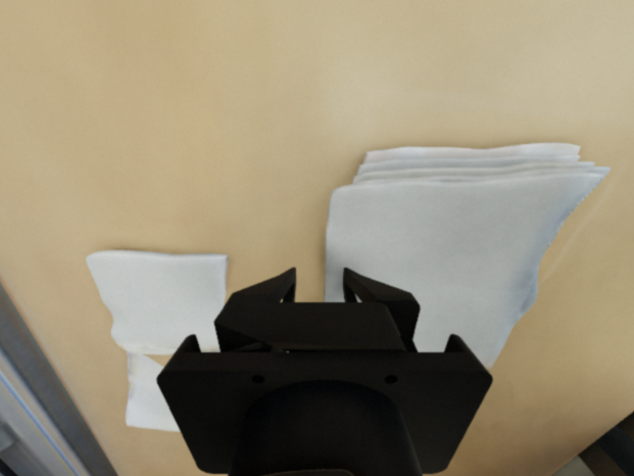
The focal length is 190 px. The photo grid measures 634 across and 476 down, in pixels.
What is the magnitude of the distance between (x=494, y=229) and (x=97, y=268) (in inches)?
14.61

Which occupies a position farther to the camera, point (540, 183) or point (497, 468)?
point (497, 468)

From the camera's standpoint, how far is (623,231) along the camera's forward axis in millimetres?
181

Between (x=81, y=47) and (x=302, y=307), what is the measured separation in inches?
10.68

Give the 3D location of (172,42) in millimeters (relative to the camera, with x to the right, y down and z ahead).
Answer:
(-114, -153, 150)

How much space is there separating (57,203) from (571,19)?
18.73 inches

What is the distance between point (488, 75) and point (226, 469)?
281 millimetres

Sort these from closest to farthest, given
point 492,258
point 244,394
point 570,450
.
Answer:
point 244,394
point 492,258
point 570,450

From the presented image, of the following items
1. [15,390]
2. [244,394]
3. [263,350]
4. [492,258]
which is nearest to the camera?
[244,394]

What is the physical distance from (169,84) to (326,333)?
0.740ft

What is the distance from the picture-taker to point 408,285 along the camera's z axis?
15.7 cm

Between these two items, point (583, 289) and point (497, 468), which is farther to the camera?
point (497, 468)

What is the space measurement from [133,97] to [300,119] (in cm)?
14.7

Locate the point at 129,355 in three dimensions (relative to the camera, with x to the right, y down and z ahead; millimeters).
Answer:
(-289, 181, 294)

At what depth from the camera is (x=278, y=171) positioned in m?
0.18

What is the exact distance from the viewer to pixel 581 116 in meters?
0.15

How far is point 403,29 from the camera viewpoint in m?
0.14

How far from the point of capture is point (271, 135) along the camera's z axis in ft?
0.56

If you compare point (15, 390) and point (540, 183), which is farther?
point (15, 390)

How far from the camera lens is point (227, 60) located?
15.2cm

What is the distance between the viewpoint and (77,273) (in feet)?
0.80

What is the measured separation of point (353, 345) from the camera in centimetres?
6.4

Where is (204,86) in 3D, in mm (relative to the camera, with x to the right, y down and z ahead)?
(-94, -126, 159)
